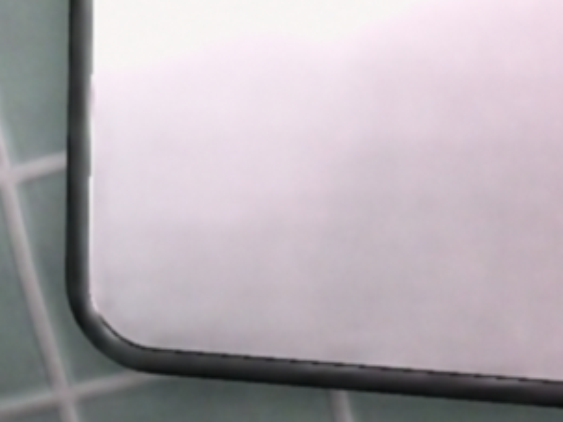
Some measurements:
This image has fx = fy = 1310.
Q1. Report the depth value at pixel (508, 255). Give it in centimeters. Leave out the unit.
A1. 21

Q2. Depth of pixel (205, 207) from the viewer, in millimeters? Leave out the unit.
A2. 215

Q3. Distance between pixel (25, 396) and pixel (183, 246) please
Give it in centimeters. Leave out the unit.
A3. 4

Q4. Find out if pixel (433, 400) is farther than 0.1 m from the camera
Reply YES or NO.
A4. YES

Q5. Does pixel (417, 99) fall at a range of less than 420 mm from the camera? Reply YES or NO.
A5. YES

